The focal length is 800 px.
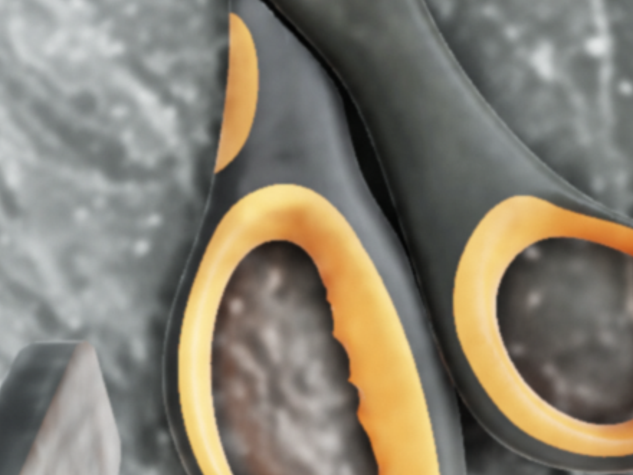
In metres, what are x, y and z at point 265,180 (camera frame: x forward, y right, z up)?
(0.110, -0.007, 0.008)

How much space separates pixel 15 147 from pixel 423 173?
0.199 ft

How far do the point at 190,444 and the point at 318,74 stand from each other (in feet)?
0.174

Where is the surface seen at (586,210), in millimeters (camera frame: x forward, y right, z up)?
(106, 37, 4)

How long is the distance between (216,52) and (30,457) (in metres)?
0.062

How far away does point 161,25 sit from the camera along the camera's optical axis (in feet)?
0.393

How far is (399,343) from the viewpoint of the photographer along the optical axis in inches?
4.22

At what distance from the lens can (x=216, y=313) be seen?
0.117 m

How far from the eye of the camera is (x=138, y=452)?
12.2 cm

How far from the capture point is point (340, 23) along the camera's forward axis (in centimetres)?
10.8

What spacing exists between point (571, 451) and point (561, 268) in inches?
1.01

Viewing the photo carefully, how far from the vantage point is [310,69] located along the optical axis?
111mm

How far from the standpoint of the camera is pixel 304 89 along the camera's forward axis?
11.1cm

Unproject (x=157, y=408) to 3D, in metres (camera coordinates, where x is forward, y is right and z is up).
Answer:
(0.122, -0.023, -0.025)

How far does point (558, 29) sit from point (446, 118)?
0.079 ft

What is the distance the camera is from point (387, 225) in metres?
0.111

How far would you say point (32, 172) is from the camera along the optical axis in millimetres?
122

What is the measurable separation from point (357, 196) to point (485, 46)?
30 mm
